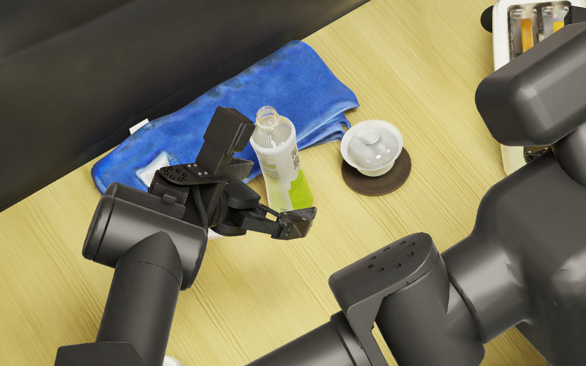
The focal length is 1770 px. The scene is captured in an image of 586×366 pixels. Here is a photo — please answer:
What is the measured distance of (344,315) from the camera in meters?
1.737

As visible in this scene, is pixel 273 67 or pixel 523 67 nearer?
pixel 523 67

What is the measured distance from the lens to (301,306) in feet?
7.927

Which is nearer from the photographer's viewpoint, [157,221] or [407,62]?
[157,221]

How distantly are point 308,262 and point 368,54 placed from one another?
1.222ft

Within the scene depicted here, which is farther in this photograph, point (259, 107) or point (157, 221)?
point (259, 107)

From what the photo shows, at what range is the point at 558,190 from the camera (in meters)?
1.736

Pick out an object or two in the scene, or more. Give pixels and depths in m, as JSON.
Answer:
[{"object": "white teacup lid", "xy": [380, 142], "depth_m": 2.468}]

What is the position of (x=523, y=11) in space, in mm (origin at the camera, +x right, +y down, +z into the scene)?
(319, -237, 2449)

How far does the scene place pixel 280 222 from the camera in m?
2.115

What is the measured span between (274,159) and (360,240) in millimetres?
185

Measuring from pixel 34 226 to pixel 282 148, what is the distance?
1.409 ft

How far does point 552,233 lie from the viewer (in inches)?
67.14

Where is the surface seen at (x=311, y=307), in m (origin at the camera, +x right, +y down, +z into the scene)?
(0.025, 0.170, 2.413)

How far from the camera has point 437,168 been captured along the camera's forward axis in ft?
8.240

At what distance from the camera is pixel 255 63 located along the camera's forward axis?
8.605 ft

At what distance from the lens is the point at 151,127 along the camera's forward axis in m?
2.584

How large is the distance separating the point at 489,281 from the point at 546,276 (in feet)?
0.192
